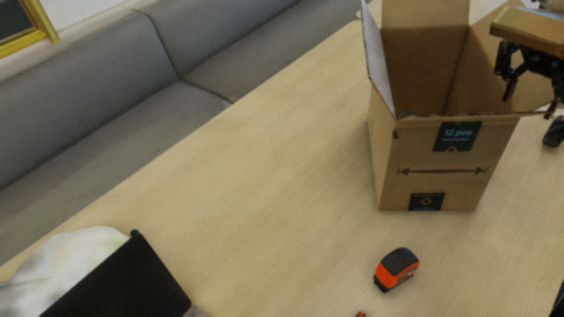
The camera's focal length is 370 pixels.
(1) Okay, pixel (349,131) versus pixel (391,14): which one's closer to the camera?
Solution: pixel (391,14)
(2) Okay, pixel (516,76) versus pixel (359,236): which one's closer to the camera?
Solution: pixel (516,76)
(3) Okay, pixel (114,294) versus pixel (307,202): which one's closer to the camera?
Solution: pixel (114,294)
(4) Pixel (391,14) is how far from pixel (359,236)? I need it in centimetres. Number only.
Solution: 51.2
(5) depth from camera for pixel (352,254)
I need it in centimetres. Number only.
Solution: 76.9
